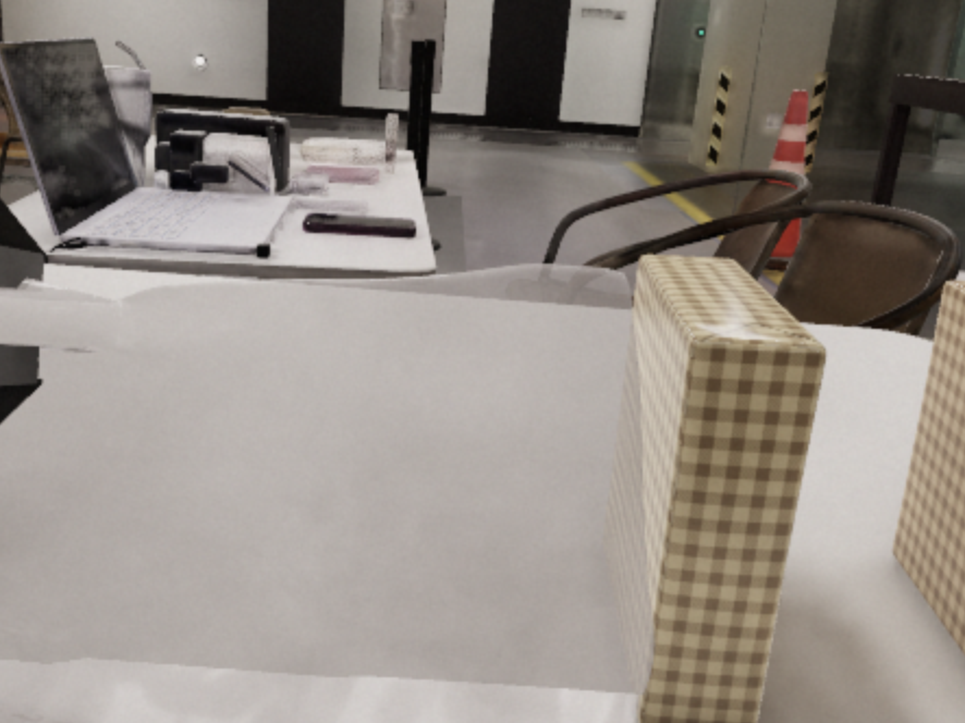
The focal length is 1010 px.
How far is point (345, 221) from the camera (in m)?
1.39
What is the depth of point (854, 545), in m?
0.36
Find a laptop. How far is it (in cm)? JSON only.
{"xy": [114, 214], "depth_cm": 132.6}
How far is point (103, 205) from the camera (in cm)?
136.7
